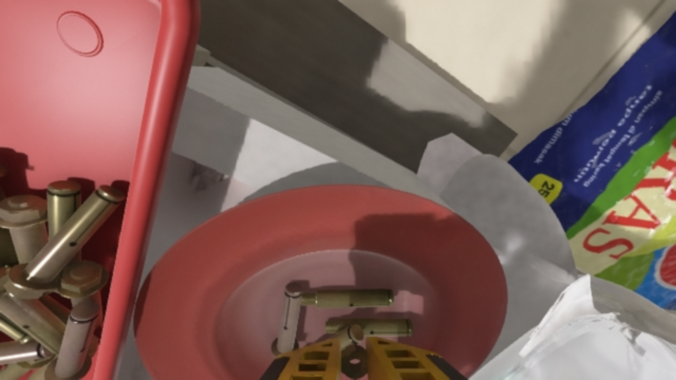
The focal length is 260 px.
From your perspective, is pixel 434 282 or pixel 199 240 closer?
pixel 199 240

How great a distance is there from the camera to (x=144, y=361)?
0.151 metres

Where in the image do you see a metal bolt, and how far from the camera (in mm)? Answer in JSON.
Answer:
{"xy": [288, 306], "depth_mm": 163}

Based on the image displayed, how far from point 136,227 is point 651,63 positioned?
546 mm

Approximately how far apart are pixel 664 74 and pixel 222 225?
21.12 inches

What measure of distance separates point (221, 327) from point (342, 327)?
0.077m

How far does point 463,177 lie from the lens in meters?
0.227

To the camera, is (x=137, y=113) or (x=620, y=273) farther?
(x=620, y=273)

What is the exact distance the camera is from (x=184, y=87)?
9.1cm

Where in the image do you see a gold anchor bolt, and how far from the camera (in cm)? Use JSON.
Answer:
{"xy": [367, 300], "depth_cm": 16.9}

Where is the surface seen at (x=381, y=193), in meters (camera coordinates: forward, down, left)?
(0.121, 0.002, -0.020)

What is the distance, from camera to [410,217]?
129 millimetres

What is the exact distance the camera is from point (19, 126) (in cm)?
11.6

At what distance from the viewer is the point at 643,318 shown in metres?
0.290

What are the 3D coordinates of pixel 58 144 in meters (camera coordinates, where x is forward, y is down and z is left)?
(0.121, -0.021, 0.128)

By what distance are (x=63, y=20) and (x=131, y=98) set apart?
33 millimetres

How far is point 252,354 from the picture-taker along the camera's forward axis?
0.609 feet

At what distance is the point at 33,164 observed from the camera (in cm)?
12.4
